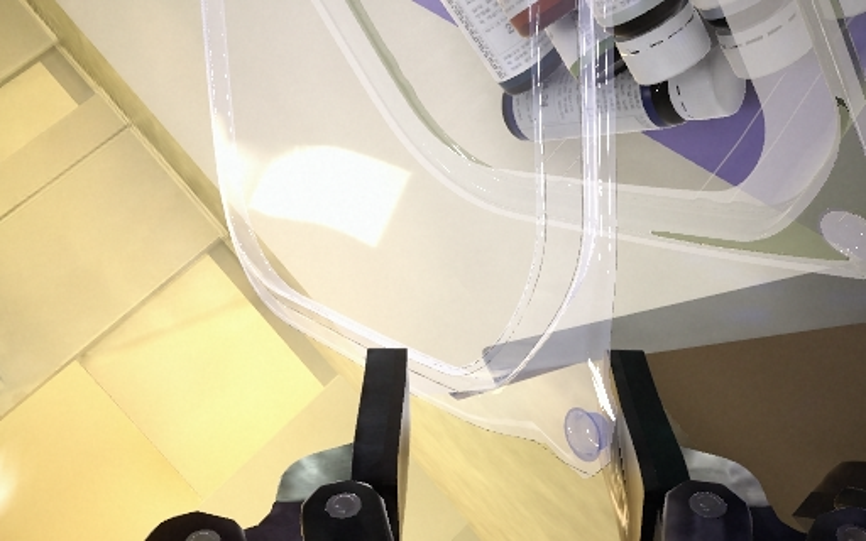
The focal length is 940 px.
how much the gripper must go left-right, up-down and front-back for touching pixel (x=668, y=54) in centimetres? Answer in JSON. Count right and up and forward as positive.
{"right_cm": 4.6, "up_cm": 3.7, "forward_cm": 8.9}
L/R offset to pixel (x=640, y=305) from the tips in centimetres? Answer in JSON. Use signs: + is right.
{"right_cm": 8.2}
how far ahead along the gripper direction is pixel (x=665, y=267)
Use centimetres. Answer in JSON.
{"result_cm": 19.8}
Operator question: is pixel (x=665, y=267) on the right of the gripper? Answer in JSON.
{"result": true}
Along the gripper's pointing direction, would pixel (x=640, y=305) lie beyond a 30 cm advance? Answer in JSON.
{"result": false}
